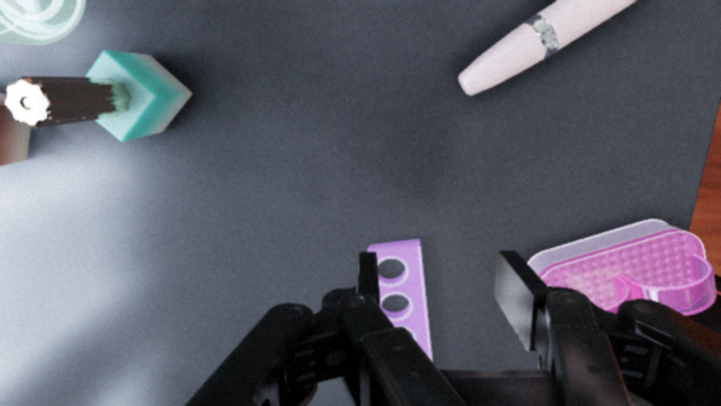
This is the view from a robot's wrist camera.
[request] Please say if the teal nail polish bottle at pixel (147,86) is on the left or right of the tool.
(A) right
(B) left
[reply] (B) left
[request] Is point (674,157) less than 30 centimetres away from the gripper tips or not?
(A) Yes
(B) No
[reply] (A) Yes
[request] For the teal nail polish bottle at pixel (147,86), give the up-or-down offset from the gripper's boresight in the wrist image.
(A) down 7 centimetres
(B) up 7 centimetres
[reply] (B) up 7 centimetres
[request] How far should the end effector advance along its axis to be level with point (214,21)?
(A) 5 centimetres
(B) 3 centimetres
[reply] (A) 5 centimetres
[request] Is the target, point (652,1), left or right of where the fingers are?
(A) right
(B) left
[reply] (A) right
